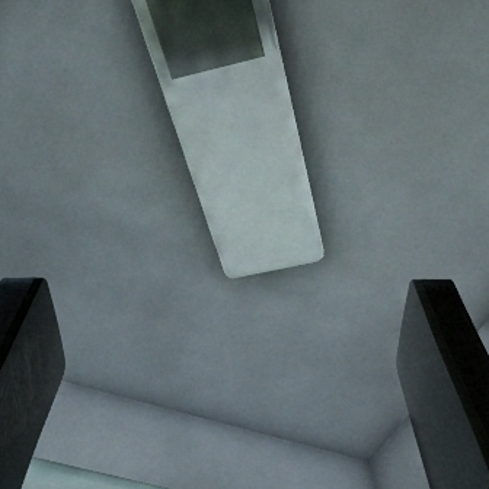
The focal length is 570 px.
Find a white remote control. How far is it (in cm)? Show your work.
Pixel: (205, 77)
Edges: (174, 125), (289, 97)
Span in the image = sqrt((289 - 174)^2 + (125 - 97)^2) = 118 px
Physical span ≈ 4.1 cm
Depth = focal length * physical span / span in the image = 570 * 4.1 / 118 = 19.8 cm
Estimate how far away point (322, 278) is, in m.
0.255
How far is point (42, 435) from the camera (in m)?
0.262
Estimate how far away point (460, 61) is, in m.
0.203
